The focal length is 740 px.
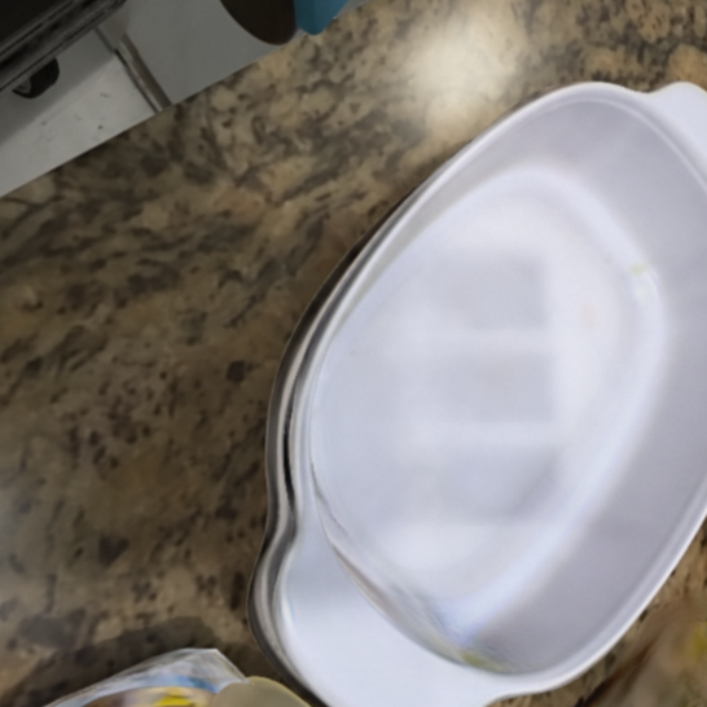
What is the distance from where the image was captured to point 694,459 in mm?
253

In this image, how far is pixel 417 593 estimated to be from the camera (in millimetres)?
241

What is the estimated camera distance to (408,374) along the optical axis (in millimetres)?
256

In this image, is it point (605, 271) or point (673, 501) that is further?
point (605, 271)

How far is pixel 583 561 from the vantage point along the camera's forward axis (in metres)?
0.243

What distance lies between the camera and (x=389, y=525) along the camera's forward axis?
0.245 metres

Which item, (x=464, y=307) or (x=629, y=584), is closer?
(x=629, y=584)

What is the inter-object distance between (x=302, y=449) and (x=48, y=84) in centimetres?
102.7

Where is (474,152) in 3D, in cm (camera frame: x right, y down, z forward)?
(3.6, -5.9, 21.6)

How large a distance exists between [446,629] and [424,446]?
0.062 metres

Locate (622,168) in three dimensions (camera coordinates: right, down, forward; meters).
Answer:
(0.100, -0.069, 0.273)

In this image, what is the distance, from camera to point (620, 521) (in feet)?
0.820

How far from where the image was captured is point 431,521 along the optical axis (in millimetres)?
253

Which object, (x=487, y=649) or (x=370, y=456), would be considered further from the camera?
(x=370, y=456)

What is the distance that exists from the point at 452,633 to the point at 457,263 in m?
0.128

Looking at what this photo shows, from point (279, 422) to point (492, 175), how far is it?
0.128 meters

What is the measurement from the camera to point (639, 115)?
10.01 inches

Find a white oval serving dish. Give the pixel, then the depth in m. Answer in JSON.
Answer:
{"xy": [426, 474], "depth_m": 0.254}
